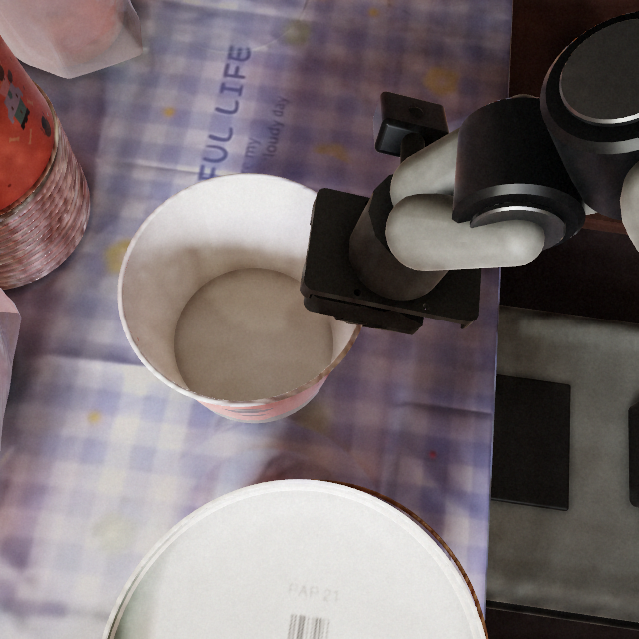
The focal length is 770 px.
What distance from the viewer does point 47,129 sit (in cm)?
61.5

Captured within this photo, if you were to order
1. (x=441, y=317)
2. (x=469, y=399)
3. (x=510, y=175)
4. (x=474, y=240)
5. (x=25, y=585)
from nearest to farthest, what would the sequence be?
(x=510, y=175)
(x=474, y=240)
(x=441, y=317)
(x=25, y=585)
(x=469, y=399)

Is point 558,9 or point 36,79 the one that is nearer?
point 36,79

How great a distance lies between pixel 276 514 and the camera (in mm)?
277

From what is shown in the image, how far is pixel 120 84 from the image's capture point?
781mm

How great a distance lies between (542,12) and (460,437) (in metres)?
0.841

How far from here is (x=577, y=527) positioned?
3.740 ft

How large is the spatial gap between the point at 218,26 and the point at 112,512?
1.672 ft

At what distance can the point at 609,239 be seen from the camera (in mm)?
1561

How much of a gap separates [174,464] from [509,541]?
0.666m

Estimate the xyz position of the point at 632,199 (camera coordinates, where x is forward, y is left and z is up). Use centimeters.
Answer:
(27.5, -11.2, 4.3)

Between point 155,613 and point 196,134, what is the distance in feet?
1.901

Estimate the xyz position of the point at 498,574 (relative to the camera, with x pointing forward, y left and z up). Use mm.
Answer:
(1112, -260, -370)

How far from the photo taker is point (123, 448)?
0.642m

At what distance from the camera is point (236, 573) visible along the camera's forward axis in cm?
26.8

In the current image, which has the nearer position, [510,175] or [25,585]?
[510,175]

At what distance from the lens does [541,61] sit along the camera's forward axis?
46.26 inches
